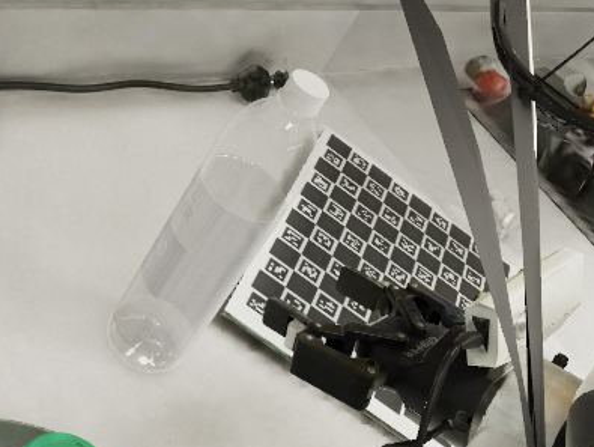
Say how far the point at (414,66) is from the water bottle near (157,318). I need it in millimetres. Return JSON.
Answer:
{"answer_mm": 844}
Which is the far one, the point at (575,297) or the point at (92,374)? Return JSON.
Answer:
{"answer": "point at (92,374)"}
Calculate the distance from the point at (575,297) to the point at (92,374). I need it in millimetres. Return JSON.
Answer:
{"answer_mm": 386}
For this photo, is the point at (298,268) or the water bottle near (157,318) closer to the camera? Return JSON.
Answer:
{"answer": "water bottle near (157,318)"}
Estimate depth: the point at (23,231). I need it in millimetres. Return JSON.
Answer:
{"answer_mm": 919}
Need depth of the point at (321,119) from the camera. I need it in millimetres. Return JSON.
Answer:
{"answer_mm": 1315}
What is the distance between the camera and the point at (44,142) (millimetres)? Return JSON.
Answer:
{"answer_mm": 1018}
From where this photo was taken, how far away is the point at (414,66) (millimetres)? Return JSON.
Answer:
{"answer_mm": 1560}
